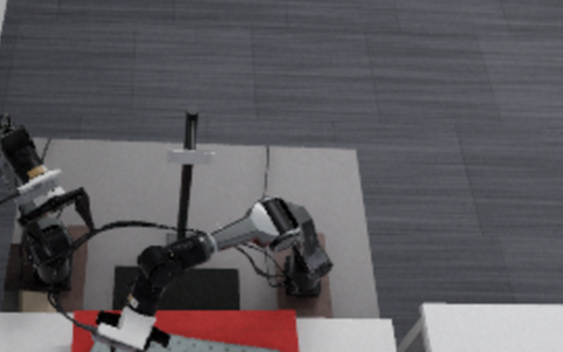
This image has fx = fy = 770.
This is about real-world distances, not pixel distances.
How far are point (399,190) and point (19,103) from each other? Answer: 151 cm.
Work out how much farther point (399,190) lies from the camera than point (172,273) does. Answer: 158 cm.
Give me the depth of point (199,36). Answer: 323 cm.
Using depth, how far is point (53,311) from point (26,242)? Answer: 25 cm.
Range to point (26,242)? Answer: 160 cm.
Please identify which of point (53,311) and point (19,103) is nearest the camera. Answer: Point (53,311).
